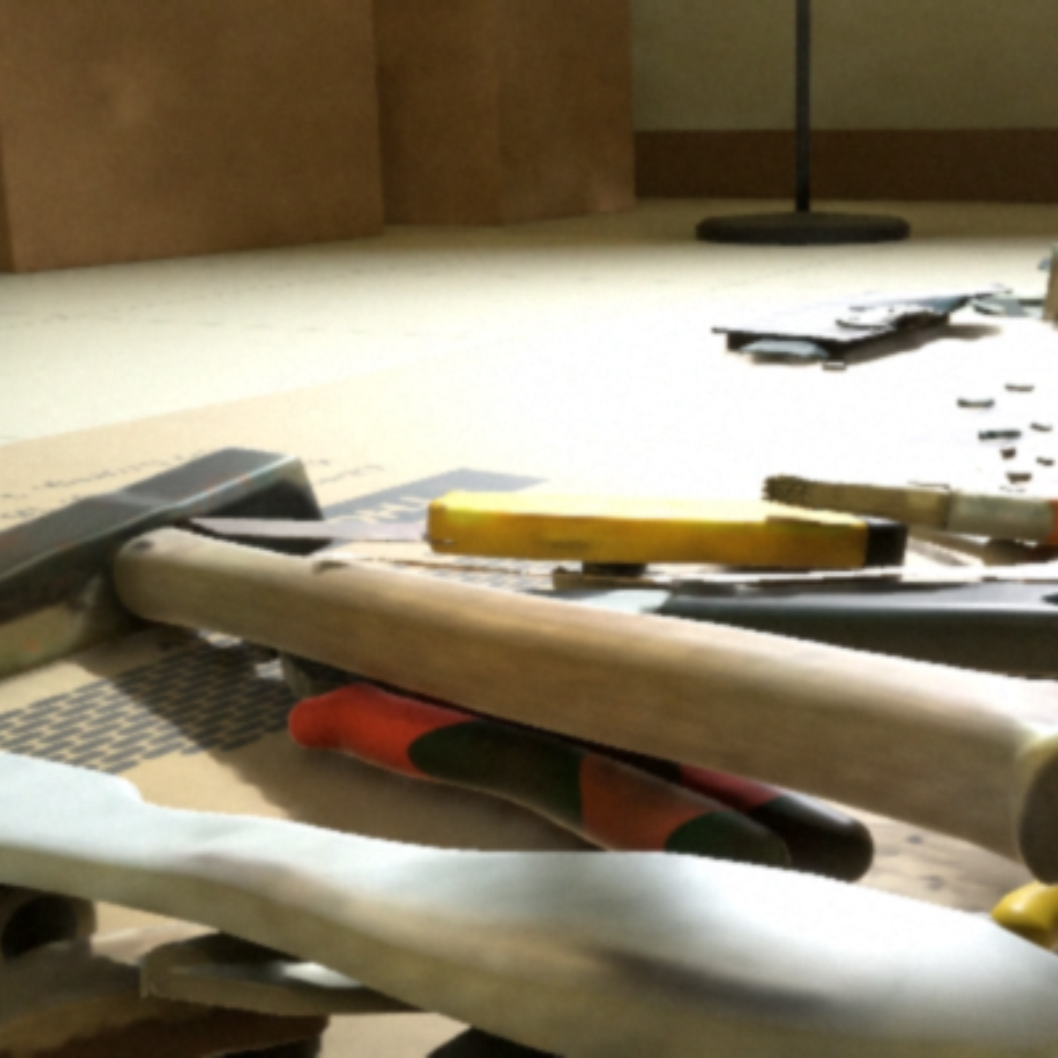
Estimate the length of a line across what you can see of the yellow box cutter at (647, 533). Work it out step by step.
True size: about 21.2 cm
Endpoints: (188, 523), (907, 539)
Size in pixels = sqrt((907 - 188)^2 + (539 - 523)^2) = 719 px
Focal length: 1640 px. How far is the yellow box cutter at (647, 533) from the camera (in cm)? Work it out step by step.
Depth = focal length * true size / size in pixels = 1640 * 21.2 / 719 = 48.4 cm
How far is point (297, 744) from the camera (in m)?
0.377
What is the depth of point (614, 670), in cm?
29.7
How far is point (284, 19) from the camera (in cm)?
188.3
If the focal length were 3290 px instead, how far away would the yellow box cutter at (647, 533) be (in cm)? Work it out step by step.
Depth = focal length * true size / size in pixels = 3290 * 21.2 / 719 = 97.0 cm
